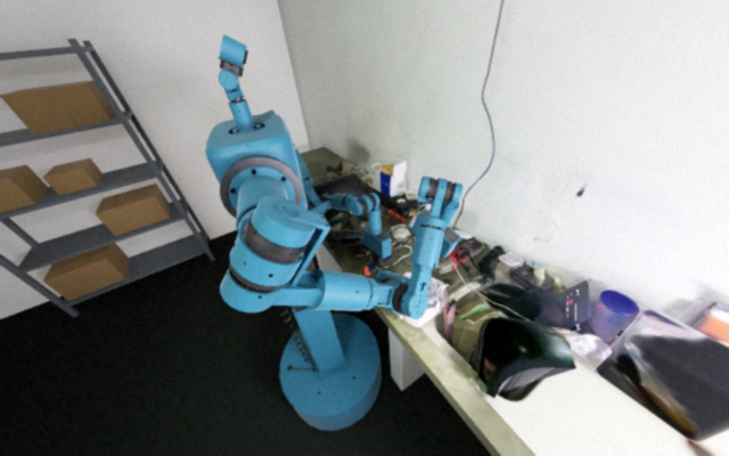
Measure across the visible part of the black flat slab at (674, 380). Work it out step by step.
True size ≈ 24.7 cm
Edge pixels: (651, 413), (706, 336)
Size in the image = √((706 − 651)² + (413 − 336)²) = 95 px
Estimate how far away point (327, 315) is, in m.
1.081
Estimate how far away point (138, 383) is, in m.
1.677
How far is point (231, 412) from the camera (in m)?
1.499
